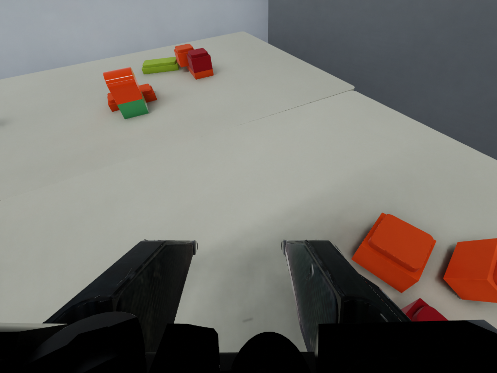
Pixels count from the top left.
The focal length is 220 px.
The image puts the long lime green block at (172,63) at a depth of 39 centimetres.
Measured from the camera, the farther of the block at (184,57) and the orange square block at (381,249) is the block.
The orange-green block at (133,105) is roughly 4 centimetres across.
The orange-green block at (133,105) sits 28 centimetres from the camera.
